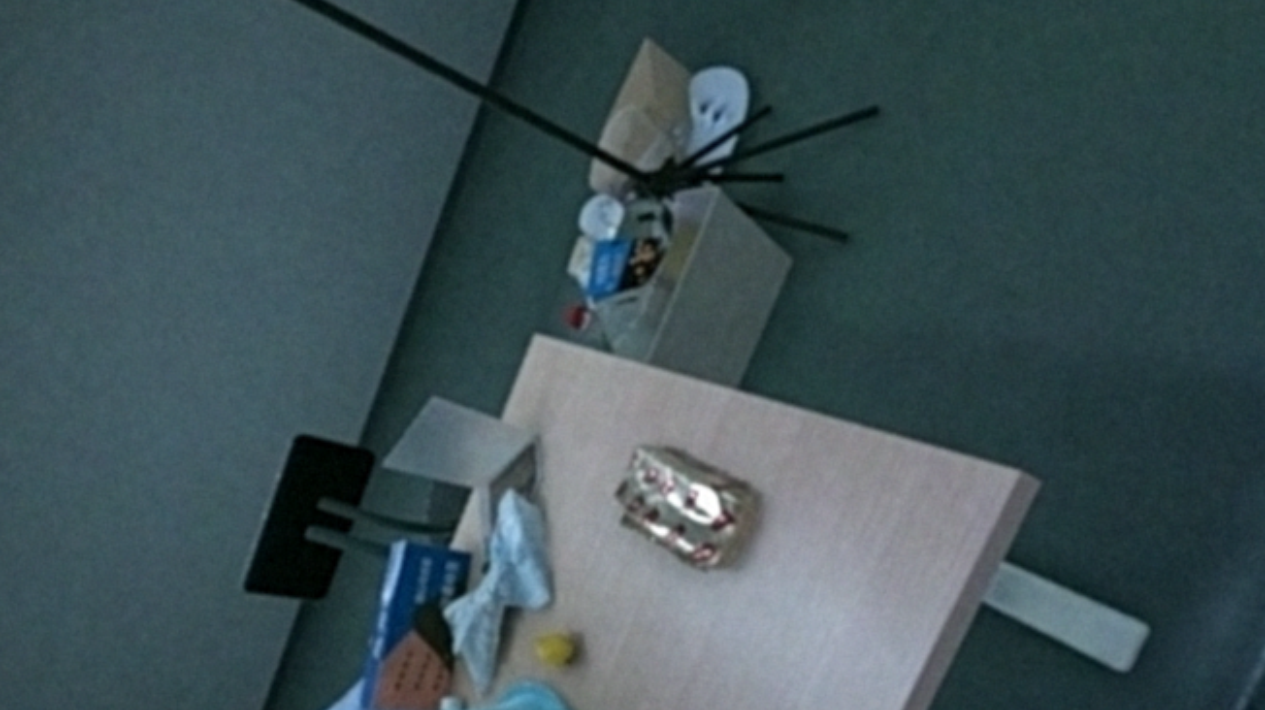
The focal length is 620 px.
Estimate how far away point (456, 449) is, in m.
0.772
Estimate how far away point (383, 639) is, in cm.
74.6
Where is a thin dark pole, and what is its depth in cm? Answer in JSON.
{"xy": [334, 14], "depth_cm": 114.2}
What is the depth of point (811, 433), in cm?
43.4
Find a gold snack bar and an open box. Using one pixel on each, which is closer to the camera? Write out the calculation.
Gold snack bar: at (676, 516), depth ≈ 48.1 cm
Open box: at (464, 441), depth ≈ 75.9 cm
Compare the depths: 48.1 < 75.9
Closer to the camera: gold snack bar
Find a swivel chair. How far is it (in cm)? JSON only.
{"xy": [290, 538], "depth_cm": 113.5}
